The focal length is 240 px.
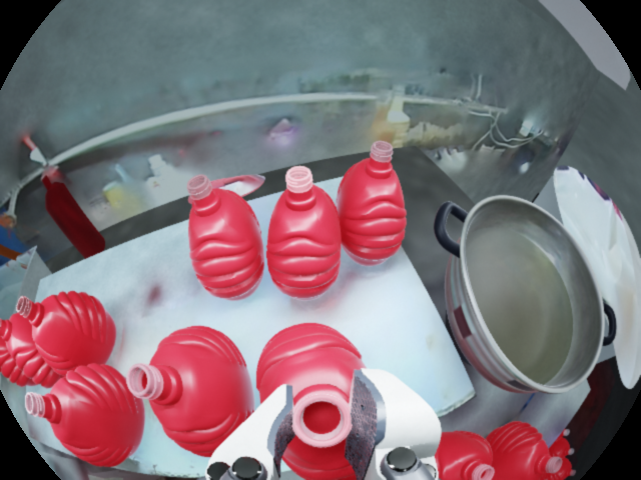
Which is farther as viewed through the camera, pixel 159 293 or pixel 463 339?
pixel 159 293

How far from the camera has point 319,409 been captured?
0.10 m

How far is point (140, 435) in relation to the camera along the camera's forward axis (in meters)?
0.17

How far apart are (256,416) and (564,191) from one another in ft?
2.74

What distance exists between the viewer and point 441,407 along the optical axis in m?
0.22

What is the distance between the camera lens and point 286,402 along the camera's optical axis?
0.251 ft

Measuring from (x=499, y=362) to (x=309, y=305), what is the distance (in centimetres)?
24.3

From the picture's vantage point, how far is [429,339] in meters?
0.27

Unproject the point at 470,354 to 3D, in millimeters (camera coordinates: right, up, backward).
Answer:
(185, -141, -238)

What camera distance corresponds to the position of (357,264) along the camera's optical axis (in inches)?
13.32

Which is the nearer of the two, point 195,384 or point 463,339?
point 195,384

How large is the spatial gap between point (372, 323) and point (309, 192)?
0.587ft

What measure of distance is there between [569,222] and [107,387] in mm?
879

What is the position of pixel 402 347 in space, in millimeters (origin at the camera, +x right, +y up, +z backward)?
(100, -132, -267)

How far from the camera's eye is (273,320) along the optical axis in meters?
0.29

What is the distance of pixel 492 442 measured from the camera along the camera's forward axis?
21.5cm

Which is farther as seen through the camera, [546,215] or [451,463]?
[546,215]
